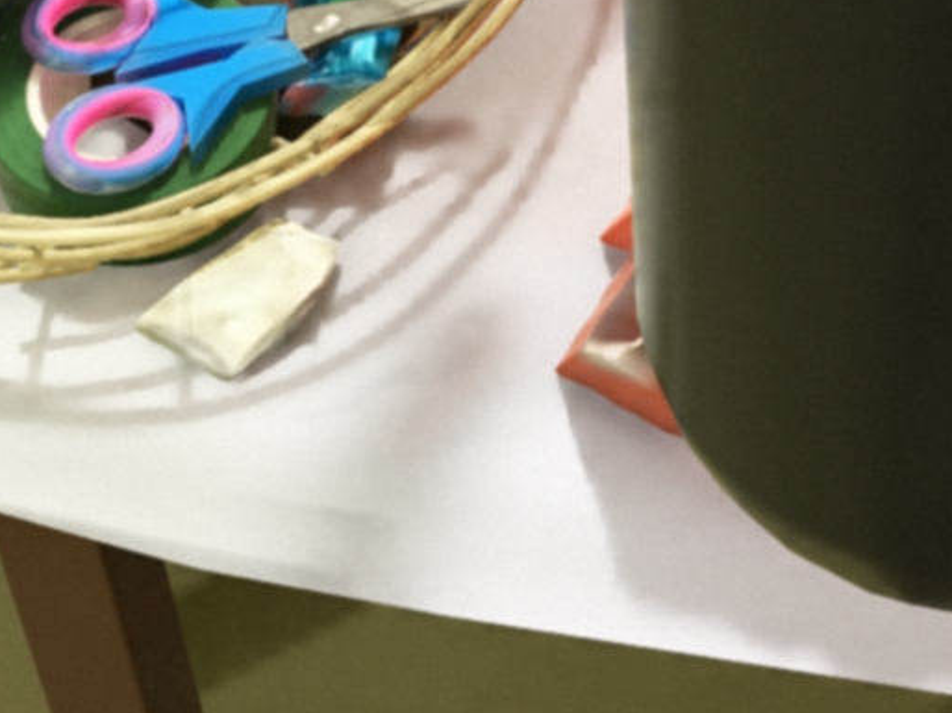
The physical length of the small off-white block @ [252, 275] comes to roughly 51 mm.
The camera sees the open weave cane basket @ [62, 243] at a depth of 1013 mm.
